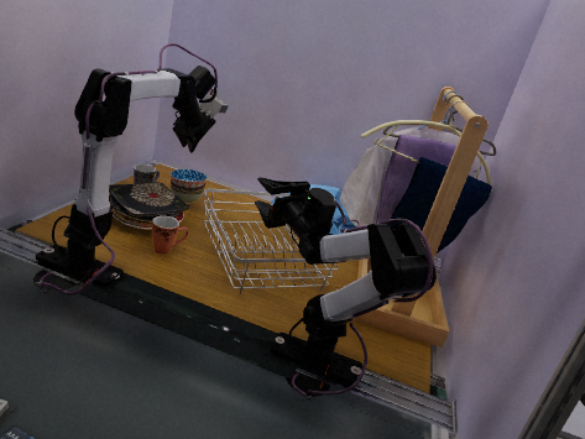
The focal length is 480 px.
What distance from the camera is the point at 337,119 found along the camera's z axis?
167.9 cm

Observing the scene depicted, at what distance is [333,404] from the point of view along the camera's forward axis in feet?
3.23

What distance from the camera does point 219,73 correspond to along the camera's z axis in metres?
1.74

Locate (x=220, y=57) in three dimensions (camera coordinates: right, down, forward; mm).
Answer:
(-260, -589, 1714)

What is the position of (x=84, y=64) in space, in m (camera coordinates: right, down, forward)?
(-0.602, -0.449, 1.374)

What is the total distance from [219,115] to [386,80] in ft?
2.07

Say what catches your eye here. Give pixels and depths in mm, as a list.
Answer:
- orange-red mug (162, 242): 1297 mm
- black square plate (124, 194): 1467 mm
- wooden clothes rack (455, 183): 1088 mm

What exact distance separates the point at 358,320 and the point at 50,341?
0.71 metres

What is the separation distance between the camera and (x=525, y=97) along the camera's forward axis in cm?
132.0

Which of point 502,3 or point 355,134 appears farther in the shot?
point 355,134

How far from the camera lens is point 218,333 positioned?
1.09 m

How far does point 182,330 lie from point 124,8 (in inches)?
39.73

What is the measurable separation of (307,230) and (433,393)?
467 millimetres

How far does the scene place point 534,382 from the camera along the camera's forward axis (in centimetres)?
71.0

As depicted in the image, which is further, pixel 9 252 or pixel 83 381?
pixel 9 252

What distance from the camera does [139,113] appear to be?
1.73 m

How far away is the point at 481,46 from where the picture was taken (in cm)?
147.2

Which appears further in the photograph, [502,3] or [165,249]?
[502,3]
